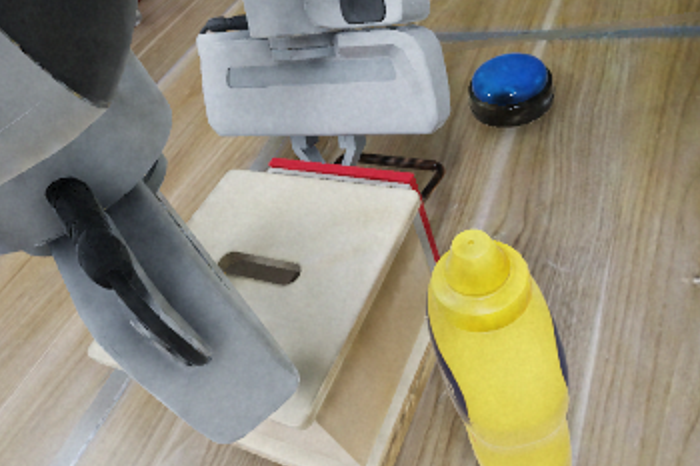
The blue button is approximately 3.3 in in width.
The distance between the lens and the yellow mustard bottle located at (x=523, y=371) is 8.5 in.
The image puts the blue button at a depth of 19.9 in.
